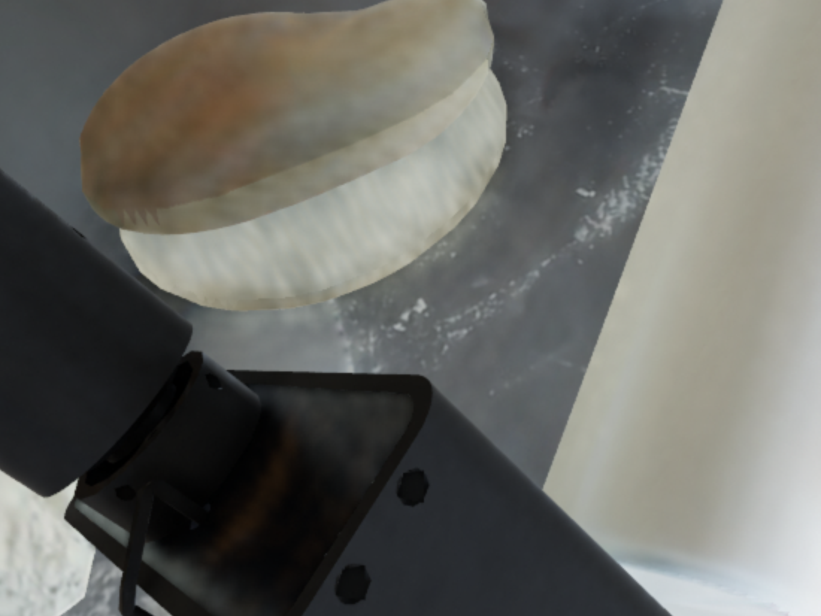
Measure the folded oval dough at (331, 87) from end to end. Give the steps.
Physical size ≈ 15.2 cm
Endpoints: (80, 171), (492, 34)
Size in the image = √((492 − 80)² + (171 − 34)²) = 434 px
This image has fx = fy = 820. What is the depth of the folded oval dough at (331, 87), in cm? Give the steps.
Distance = focal length × physical size / size in the image = 820 × 15.2 / 434 = 28.7 cm
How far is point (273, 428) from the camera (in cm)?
15.5
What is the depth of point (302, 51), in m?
0.282
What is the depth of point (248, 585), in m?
0.120
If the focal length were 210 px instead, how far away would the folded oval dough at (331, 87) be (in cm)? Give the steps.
Distance = focal length × physical size / size in the image = 210 × 15.2 / 434 = 7.4 cm
